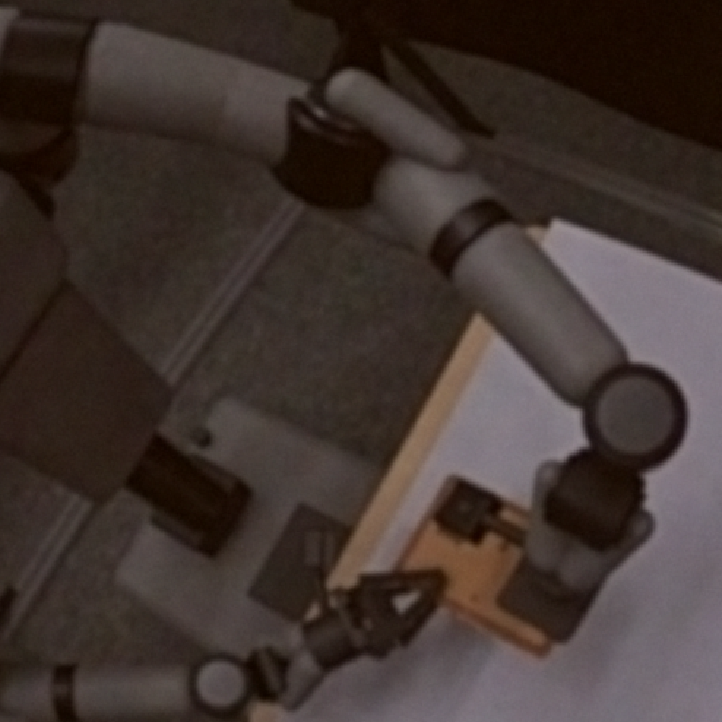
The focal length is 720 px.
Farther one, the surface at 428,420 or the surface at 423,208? The surface at 428,420
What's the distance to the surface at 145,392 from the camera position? Around 77.5 cm
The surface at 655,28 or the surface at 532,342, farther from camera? The surface at 655,28
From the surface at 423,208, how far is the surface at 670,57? Around 151.2 cm
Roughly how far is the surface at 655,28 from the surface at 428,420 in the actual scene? Around 127.2 cm
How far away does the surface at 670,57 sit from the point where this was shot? Around 160.7 cm
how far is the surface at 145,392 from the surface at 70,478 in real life Around 12.7 cm
